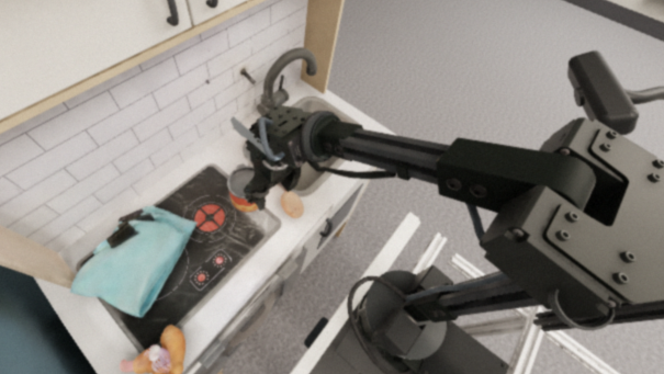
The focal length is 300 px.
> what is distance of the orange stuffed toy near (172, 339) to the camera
Approx. 0.401 metres.
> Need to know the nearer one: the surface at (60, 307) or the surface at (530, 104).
The surface at (60, 307).
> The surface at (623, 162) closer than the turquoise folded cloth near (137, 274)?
Yes.
